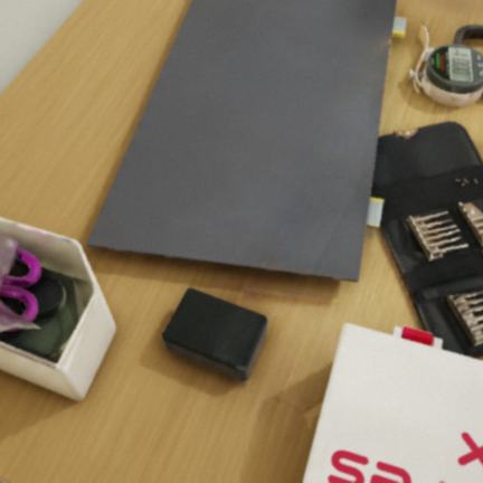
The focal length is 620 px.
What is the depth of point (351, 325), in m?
0.376
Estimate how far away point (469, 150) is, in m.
0.521
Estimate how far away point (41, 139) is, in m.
0.540
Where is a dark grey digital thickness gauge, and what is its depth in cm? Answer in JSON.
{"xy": [466, 66], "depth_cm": 55.1}
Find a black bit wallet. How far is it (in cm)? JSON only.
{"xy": [427, 160], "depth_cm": 51.5}
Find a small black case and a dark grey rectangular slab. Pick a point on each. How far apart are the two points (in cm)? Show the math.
Small black case: at (205, 332), depth ≈ 41.4 cm
Dark grey rectangular slab: at (248, 116), depth ≈ 52.7 cm
Offset in the image plane ≈ 16.9 cm
Depth offset = 52.7 - 41.4 = 11.3 cm
Total distance = √(offset in the image plane² + depth offset²) = √(16.9² + 11.3²) = 20.3 cm
